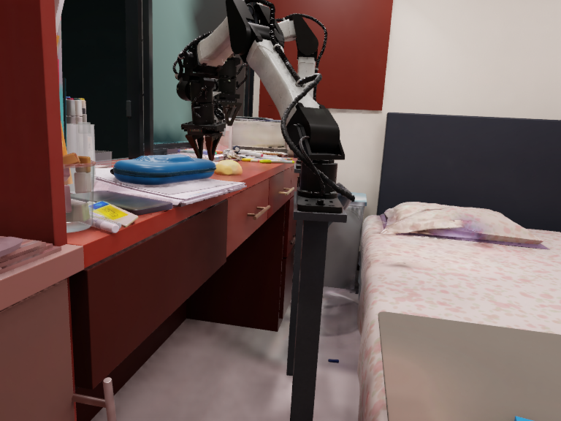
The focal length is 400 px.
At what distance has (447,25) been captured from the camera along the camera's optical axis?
2.310m

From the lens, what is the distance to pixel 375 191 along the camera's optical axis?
2.560m

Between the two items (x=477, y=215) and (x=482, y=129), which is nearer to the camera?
(x=477, y=215)

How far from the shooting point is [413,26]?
234.4 centimetres

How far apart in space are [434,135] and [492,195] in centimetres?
48.4

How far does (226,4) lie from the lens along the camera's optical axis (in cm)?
82.1

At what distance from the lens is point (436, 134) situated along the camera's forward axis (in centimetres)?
233.7

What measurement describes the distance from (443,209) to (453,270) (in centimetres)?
60.9

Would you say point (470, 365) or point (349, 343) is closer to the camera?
point (470, 365)

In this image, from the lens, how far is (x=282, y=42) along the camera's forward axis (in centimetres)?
80.1

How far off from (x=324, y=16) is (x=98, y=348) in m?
2.403

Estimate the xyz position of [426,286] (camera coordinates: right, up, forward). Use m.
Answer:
(0.443, -0.231, 1.225)

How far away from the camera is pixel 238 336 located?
1747mm

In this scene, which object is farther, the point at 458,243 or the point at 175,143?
the point at 458,243

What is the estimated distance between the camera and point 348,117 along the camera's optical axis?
250.8 cm

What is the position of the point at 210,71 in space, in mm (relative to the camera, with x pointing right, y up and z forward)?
(-177, 350, 1025)

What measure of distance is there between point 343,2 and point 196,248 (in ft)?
7.130
